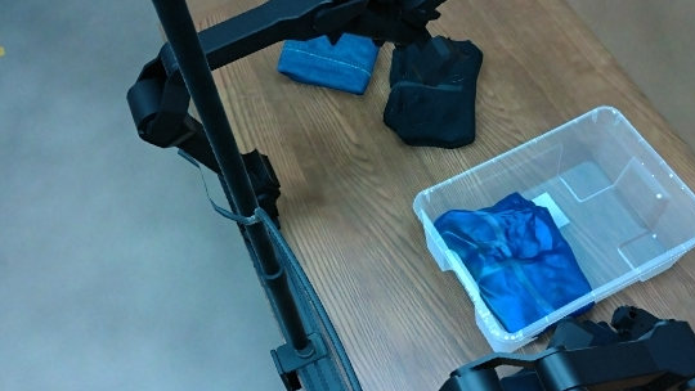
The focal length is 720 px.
<question>What's the range from the camera to the clear plastic container at pixel (645,214) (feet)?</question>
<answer>3.9ft.</answer>
<question>What's the range from the camera to the spot at pixel (111,306) (feet)?</question>
<answer>6.8ft.</answer>
<question>What's the range from the camera to the spot at pixel (385,112) (feet)?</question>
<answer>4.5ft.</answer>
<question>What's the range from the camera to the spot at pixel (45,234) (feet)?</question>
<answer>7.2ft.</answer>
<question>What's the range from the camera to the spot at pixel (449,368) (feet)?</question>
<answer>3.7ft.</answer>
